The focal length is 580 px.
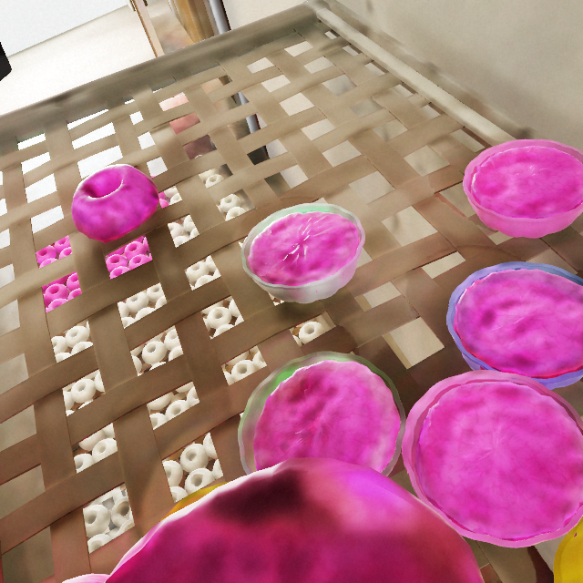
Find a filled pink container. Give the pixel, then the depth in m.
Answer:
[561, 220], 0.282 m

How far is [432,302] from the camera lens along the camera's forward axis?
288 millimetres

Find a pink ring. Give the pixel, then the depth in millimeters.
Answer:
(121, 209), 362 millimeters

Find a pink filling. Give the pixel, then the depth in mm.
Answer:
(518,472), 197 mm

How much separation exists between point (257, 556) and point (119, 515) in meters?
1.04

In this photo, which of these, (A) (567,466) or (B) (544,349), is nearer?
(A) (567,466)

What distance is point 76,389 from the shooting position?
3.969 feet

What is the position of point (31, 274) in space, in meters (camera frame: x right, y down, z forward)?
(-0.165, -0.011, 0.367)

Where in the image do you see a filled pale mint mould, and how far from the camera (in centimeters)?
(330, 285), 27.9 centimeters

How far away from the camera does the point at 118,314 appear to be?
1.078 feet

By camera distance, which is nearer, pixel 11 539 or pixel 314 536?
pixel 314 536

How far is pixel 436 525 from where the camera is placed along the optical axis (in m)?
0.08

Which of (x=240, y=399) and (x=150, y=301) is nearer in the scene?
(x=240, y=399)

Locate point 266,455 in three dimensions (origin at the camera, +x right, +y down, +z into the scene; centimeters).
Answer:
(-1.0, 6.3, 22.0)

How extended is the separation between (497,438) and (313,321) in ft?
3.31

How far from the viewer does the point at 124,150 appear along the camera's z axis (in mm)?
446

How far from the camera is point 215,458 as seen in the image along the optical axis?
41.65 inches

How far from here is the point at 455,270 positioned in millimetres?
300

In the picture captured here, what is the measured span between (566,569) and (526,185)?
182mm

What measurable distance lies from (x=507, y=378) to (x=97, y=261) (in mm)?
255

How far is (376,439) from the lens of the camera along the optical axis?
21.2 cm

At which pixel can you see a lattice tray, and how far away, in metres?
[422, 78], 0.421 metres
